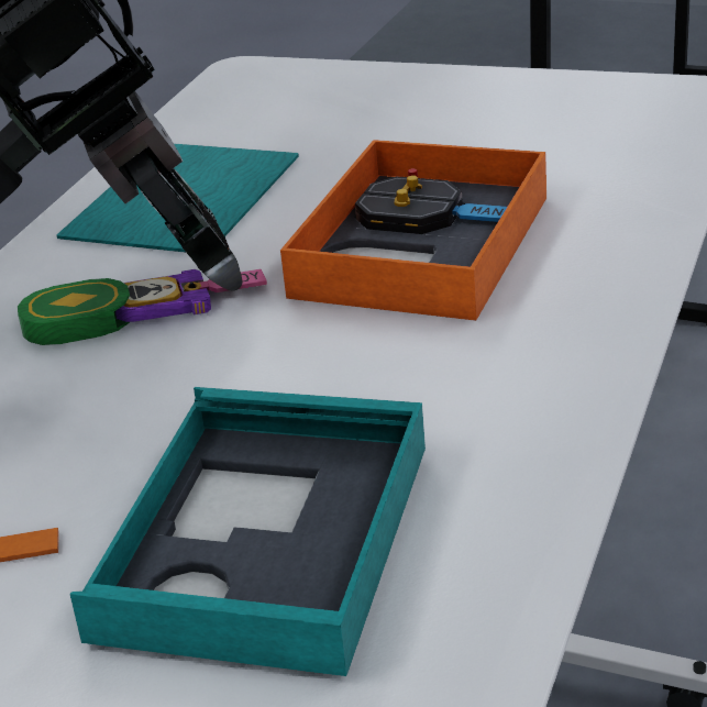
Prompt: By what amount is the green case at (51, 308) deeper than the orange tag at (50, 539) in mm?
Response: 225mm

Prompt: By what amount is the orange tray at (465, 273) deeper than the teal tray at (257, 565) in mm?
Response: 226mm

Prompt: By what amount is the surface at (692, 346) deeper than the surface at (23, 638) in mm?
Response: 1664mm

